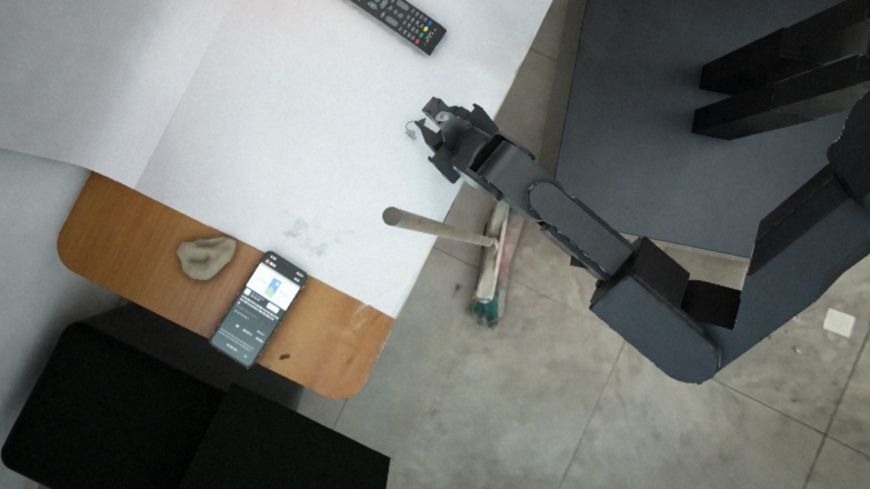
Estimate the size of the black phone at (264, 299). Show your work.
True span ≈ 16.1 cm
Endpoints: (228, 356), (289, 261)
Span in the image = sqrt((289 - 228)^2 + (356 - 261)^2) = 113 px
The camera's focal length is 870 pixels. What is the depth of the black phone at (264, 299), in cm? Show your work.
Depth = focal length * true span / span in the image = 870 * 16.1 / 113 = 124.0 cm
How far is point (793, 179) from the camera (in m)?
1.807
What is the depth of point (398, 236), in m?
1.290
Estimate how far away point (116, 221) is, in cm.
127.4
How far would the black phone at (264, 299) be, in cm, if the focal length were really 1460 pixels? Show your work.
Depth = focal length * true span / span in the image = 1460 * 16.1 / 113 = 208.0 cm
